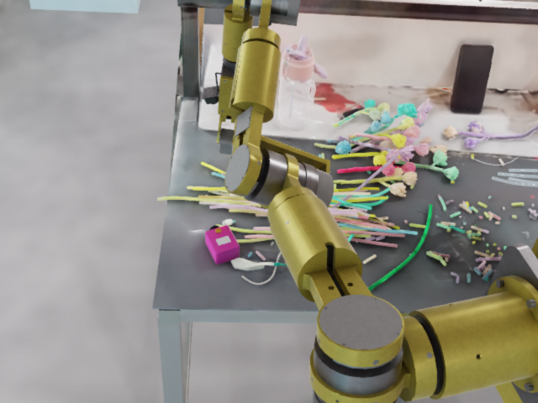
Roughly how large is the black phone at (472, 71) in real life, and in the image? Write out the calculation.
Actual span ~ 16.1 cm
Endpoints: (465, 109), (478, 44)
Apparent span = sqrt((478 - 465)**2 + (109 - 44)**2) = 66 px
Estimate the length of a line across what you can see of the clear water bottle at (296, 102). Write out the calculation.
Actual span ~ 8.2 cm
Endpoints: (278, 101), (313, 103)
Apparent span = sqrt((313 - 278)**2 + (103 - 101)**2) = 35 px
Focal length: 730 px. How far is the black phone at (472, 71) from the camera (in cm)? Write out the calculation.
Distance from the camera = focal length * actual span / apparent span = 730 * 16.1 / 66 = 178.1 cm
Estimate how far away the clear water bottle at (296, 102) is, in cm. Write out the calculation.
Distance from the camera = focal length * actual span / apparent span = 730 * 8.2 / 35 = 171.0 cm
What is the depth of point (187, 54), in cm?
165.6
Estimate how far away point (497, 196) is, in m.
1.57
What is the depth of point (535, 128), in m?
1.69
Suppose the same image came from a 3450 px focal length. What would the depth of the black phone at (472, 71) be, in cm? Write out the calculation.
Distance from the camera = focal length * actual span / apparent span = 3450 * 16.1 / 66 = 841.6 cm
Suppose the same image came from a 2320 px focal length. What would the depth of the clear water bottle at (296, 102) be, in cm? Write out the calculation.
Distance from the camera = focal length * actual span / apparent span = 2320 * 8.2 / 35 = 543.5 cm
